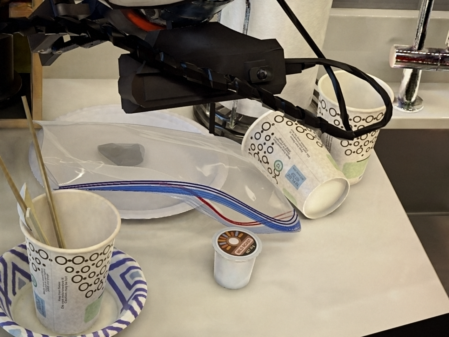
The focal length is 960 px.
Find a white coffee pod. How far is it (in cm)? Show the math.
Position in the image: (231, 245)
Edge pixels: (236, 227), (236, 288)
Size in the image = 288 - 227 = 61 px
True size ≈ 6.2 cm
Depth = focal length · true size / size in the image = 960 · 6.2 / 61 = 97.6 cm
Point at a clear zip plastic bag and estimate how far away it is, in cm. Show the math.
Position in the image: (187, 169)
Edge pixels: (41, 142), (284, 194)
Size in the image = √((284 - 41)² + (194 - 142)²) = 249 px
True size ≈ 26.2 cm
Depth = focal length · true size / size in the image = 960 · 26.2 / 249 = 101.0 cm
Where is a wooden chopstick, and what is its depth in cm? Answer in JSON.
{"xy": [36, 144], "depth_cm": 86.8}
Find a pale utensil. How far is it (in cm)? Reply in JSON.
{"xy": [31, 218], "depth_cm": 81.5}
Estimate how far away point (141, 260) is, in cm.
100.0
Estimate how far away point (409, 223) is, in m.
1.105
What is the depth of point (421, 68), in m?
1.279
